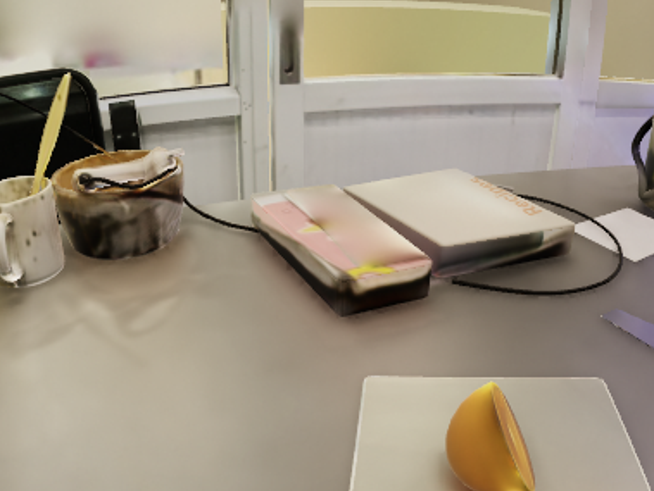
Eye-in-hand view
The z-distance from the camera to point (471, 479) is 339 mm.
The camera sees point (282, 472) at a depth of 374 mm.
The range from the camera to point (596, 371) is 475 mm.
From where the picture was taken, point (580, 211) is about 798 mm away.
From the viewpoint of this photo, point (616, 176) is 947 mm away.
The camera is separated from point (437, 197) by 706 mm.
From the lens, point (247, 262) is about 637 mm away.
